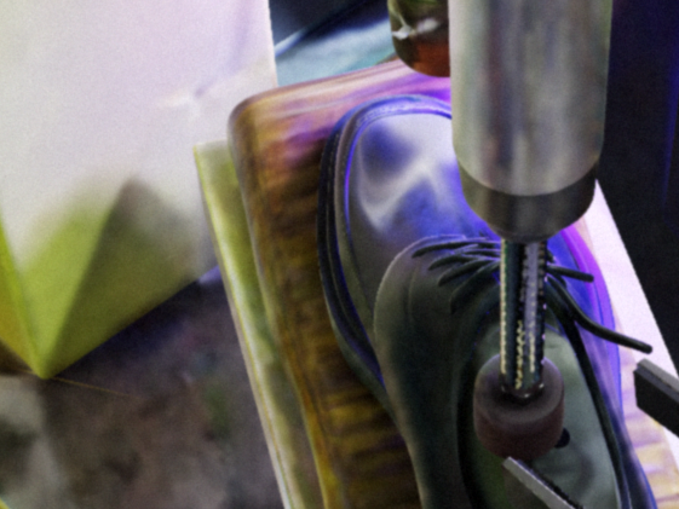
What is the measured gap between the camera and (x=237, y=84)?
1.059 meters

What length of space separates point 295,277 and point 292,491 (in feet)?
0.322

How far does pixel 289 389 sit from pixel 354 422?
55 millimetres

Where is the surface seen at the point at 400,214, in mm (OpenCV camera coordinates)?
(25, -17, 856)

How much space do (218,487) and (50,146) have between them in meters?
0.202

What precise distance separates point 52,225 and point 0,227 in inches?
1.31

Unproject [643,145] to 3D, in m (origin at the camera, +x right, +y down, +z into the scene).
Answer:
(0.300, -0.107, 2.051)

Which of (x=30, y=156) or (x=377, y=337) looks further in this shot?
(x=30, y=156)

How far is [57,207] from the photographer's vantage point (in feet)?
3.348

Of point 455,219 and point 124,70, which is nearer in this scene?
point 455,219

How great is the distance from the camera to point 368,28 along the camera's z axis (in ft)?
5.097

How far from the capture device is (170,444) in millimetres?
1078

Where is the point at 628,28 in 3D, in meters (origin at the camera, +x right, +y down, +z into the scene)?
(0.299, -0.234, 2.150)

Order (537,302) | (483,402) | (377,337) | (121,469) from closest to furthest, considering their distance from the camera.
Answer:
1. (537,302)
2. (483,402)
3. (377,337)
4. (121,469)

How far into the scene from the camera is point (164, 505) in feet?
3.459

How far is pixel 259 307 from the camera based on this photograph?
95.0 centimetres

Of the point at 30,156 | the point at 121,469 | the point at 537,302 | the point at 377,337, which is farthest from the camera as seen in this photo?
the point at 121,469

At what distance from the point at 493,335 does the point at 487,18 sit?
23.0 centimetres

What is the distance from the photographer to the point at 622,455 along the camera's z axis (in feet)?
2.518

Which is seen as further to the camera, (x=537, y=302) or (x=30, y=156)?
(x=30, y=156)

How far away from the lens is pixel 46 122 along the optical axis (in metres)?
0.975

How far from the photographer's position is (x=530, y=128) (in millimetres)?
576

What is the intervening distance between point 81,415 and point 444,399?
1.217 ft
